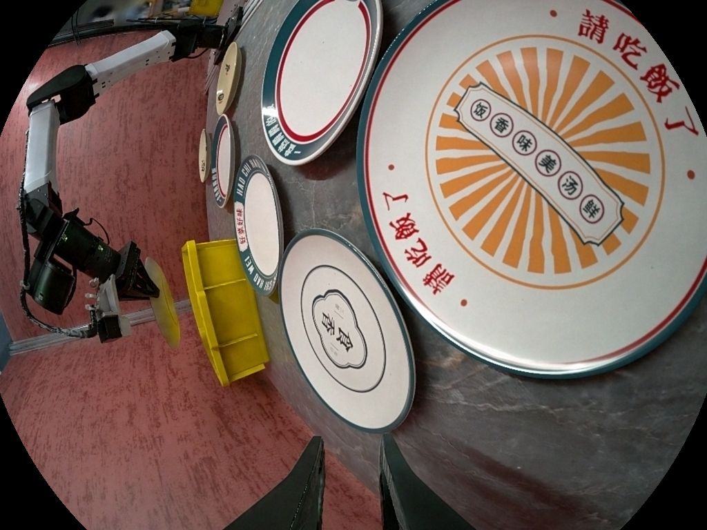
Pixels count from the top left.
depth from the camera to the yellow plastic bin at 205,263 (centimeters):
34.9
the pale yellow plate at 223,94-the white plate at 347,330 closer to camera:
white plate
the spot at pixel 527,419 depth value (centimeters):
10.0
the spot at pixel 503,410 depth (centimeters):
11.2
